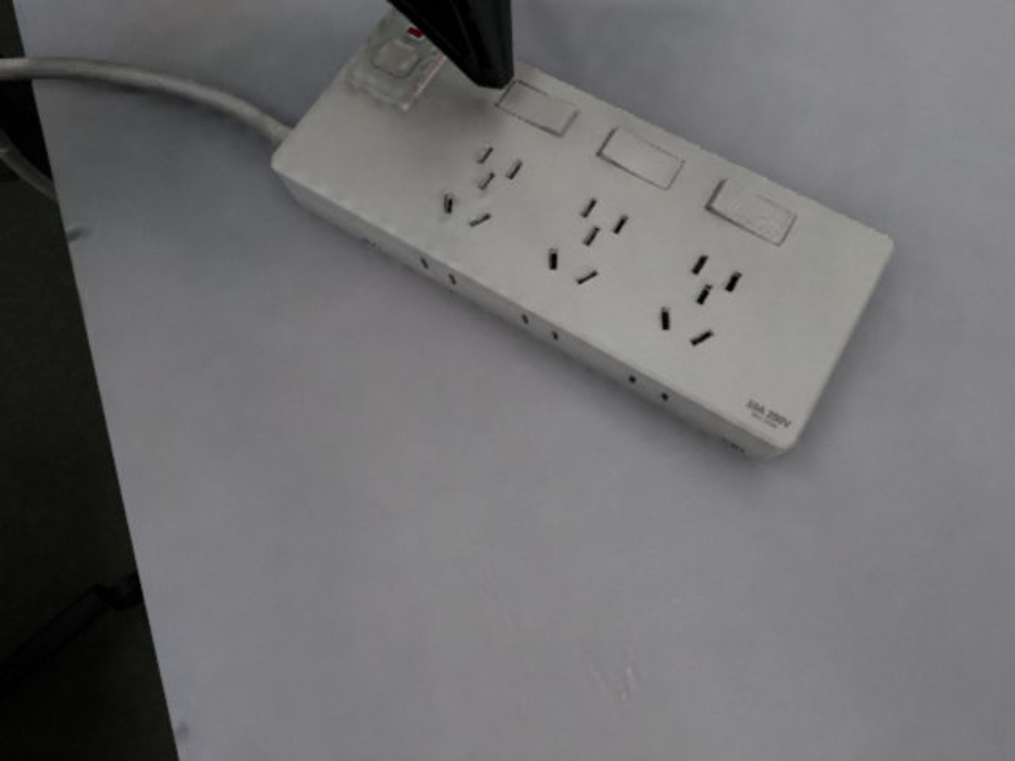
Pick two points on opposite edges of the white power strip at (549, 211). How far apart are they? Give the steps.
Real span ≈ 21.2 cm
Opposite edges: (319, 96), (840, 357)
Apparent span = √((840 − 319)² + (357 − 96)²) = 583 px
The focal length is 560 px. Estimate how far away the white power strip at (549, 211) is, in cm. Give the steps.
Depth = focal length × real span / apparent span = 560 × 21.2 / 583 = 20.4 cm
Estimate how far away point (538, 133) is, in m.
0.209
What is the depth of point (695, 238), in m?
0.197
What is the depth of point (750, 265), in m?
0.193
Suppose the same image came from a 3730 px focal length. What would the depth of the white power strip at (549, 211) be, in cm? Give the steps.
Depth = focal length × real span / apparent span = 3730 × 21.2 / 583 = 135.6 cm
